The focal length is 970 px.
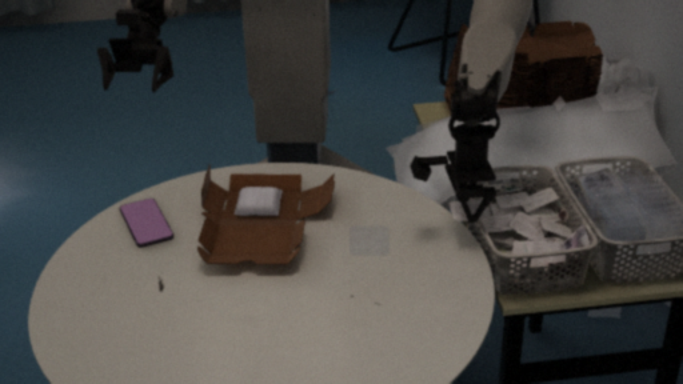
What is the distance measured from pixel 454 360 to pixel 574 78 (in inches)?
35.28

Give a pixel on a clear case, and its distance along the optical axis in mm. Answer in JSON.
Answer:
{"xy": [363, 238], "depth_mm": 1768}

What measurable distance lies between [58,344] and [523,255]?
0.792m

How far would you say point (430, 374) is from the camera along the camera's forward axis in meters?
1.490

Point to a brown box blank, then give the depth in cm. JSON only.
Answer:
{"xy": [239, 243], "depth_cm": 176.1}

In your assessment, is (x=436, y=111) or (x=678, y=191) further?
(x=678, y=191)

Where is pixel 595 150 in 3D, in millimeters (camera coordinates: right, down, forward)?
(550, -91, 2102)

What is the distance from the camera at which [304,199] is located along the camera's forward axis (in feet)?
6.242

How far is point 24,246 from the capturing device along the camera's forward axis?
10.534ft

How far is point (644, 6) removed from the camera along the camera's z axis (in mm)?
3306

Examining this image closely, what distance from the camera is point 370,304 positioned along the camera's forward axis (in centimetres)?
163.4

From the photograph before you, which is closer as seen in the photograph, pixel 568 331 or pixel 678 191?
pixel 568 331

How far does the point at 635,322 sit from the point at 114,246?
5.416ft

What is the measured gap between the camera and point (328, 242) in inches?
70.44

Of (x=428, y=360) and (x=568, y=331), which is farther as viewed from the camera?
(x=568, y=331)

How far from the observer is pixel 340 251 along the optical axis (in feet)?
5.787

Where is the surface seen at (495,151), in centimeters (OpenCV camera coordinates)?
(32.9, -8.7, 207.2)

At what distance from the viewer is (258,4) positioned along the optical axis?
212.8 cm

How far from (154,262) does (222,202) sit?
0.698 feet

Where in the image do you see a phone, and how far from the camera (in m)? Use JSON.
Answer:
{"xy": [150, 231], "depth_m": 1.814}
